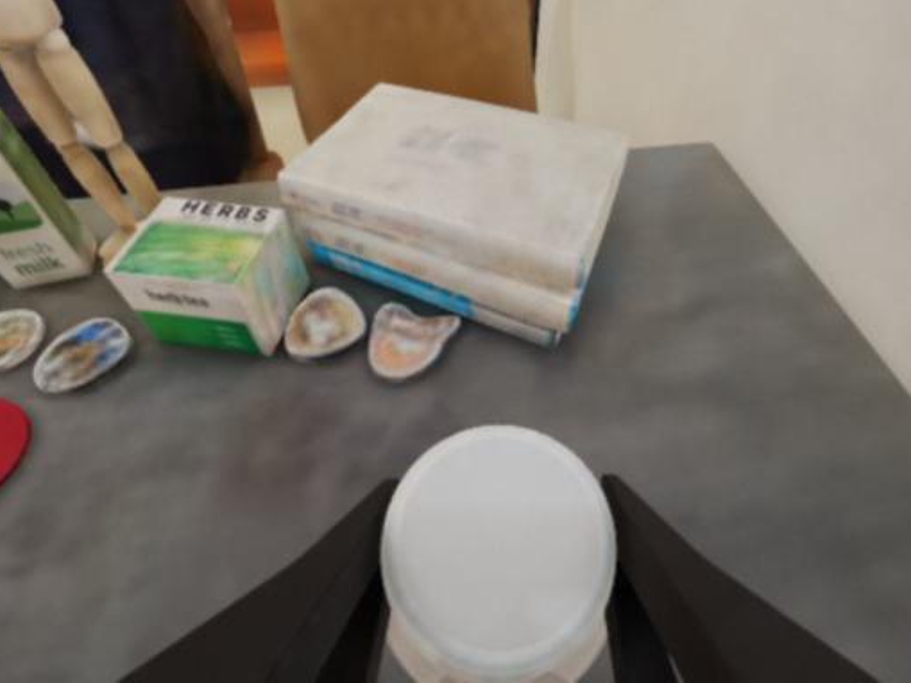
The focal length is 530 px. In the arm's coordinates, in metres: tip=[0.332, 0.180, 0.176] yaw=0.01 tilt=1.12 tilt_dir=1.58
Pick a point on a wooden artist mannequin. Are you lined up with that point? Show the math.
Wooden artist mannequin: pixel (17, 13)
Going straight down, the gripper lands at: (492, 627)
Error right in the picture ≈ -0.263 m
Error up in the picture ≈ 0.262 m
Picture right, in the arm's axes = (cos(yaw), sin(yaw)) = (cos(0.01), sin(0.01)) = (1.000, 0.010)
Picture up, in the arm's axes = (-sin(yaw), cos(yaw)) = (-0.010, 1.000)
Move = error right · picture right + error up · picture up = -0.263 · (1.000, 0.010) + 0.262 · (-0.010, 1.000) = (-0.266, 0.259) m
Goal = tip + move = (0.332, 0.180) + (-0.266, 0.259) = (0.066, 0.439) m
Distance to move = √((-0.266)² + 0.259²) = 0.371 m
Lined up (within 0.02 m)? 0.371 ≥ 0.02, so no
